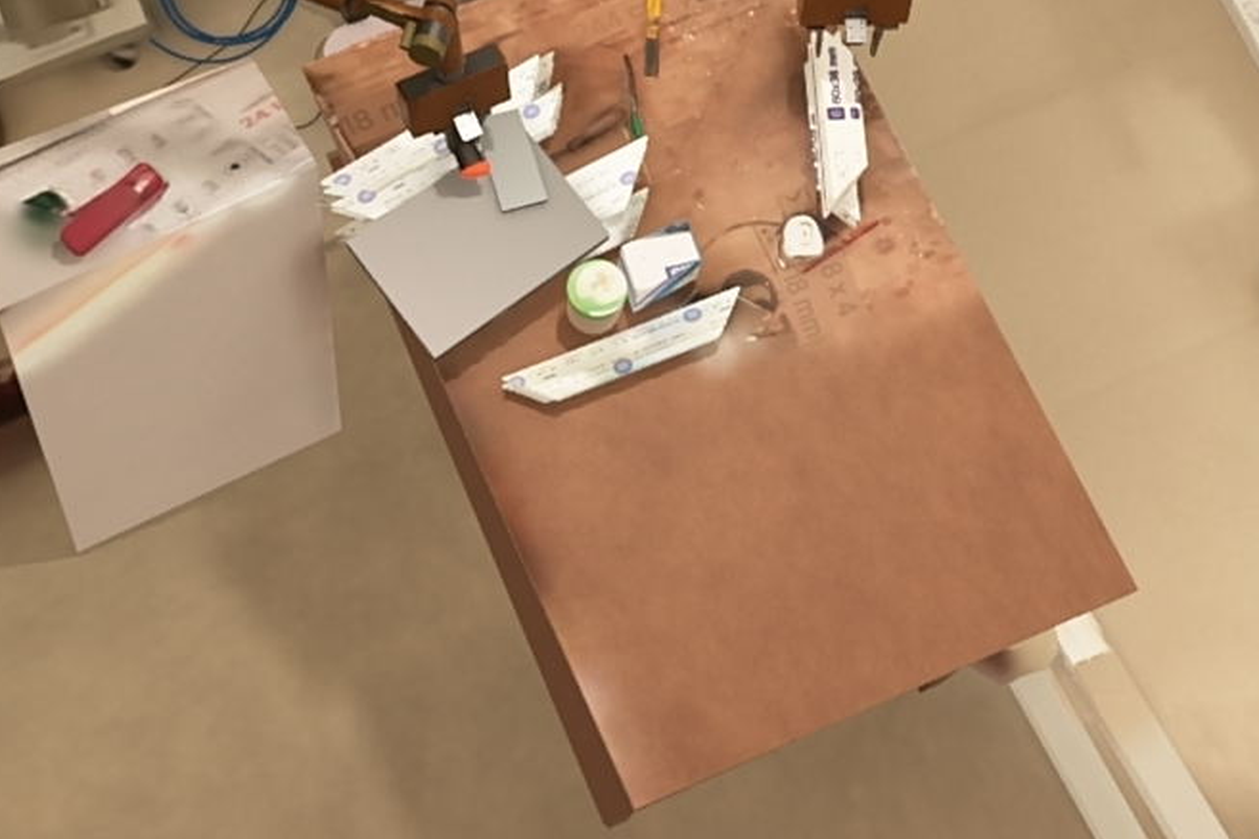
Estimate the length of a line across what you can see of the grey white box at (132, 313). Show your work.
Real size ≈ 50.7 cm
Opposite edges: (11, 355), (324, 249)
Apparent size = √((324 - 11)² + (355 - 249)²) = 330 px
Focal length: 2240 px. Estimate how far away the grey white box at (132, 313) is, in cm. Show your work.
Depth = focal length × real size / apparent size = 2240 × 50.7 / 330 = 344.1 cm
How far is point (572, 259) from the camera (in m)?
3.241
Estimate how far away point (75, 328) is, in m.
3.404
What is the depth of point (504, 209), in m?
3.254
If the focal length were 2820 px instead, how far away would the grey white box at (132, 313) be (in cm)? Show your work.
Depth = focal length × real size / apparent size = 2820 × 50.7 / 330 = 433.3 cm
